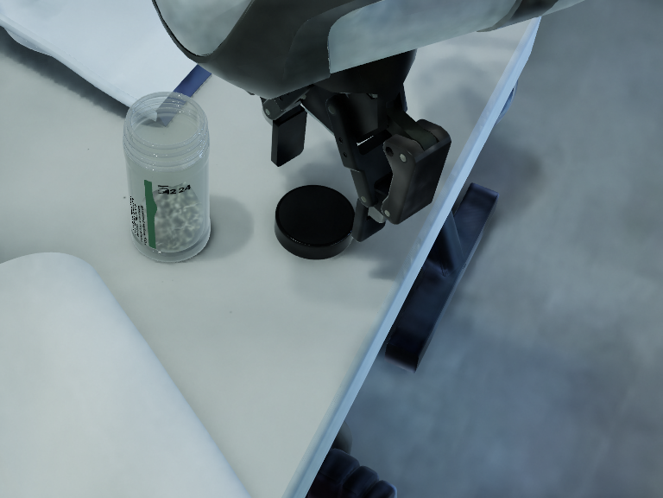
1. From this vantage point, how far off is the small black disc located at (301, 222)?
27 in.
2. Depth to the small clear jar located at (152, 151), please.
24 in.
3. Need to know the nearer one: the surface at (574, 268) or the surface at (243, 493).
The surface at (243, 493).
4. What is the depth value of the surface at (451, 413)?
64 in.
